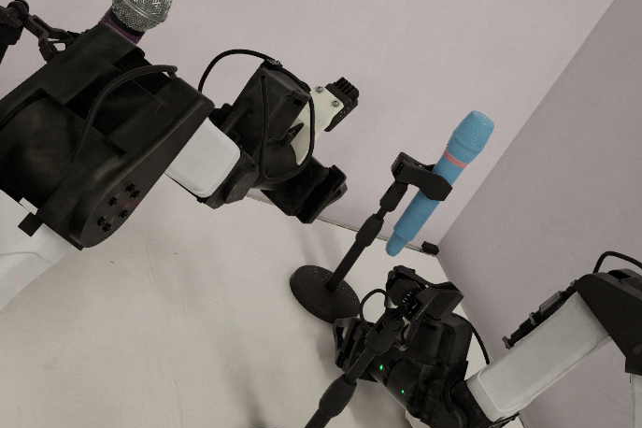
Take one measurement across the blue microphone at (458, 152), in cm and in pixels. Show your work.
True size ≈ 9.8 cm
Opposite edges: (443, 177), (484, 114)
Size in pixels = sqrt((484 - 443)^2 + (177 - 114)^2) = 75 px
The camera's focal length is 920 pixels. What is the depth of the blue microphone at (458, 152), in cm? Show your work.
Distance from the camera = focal length * true size / size in pixels = 920 * 9.8 / 75 = 120.2 cm
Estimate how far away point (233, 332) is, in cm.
114.4
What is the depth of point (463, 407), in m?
1.014
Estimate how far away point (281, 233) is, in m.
1.404
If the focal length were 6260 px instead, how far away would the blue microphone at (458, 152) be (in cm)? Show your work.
Distance from the camera = focal length * true size / size in pixels = 6260 * 9.8 / 75 = 818.0 cm
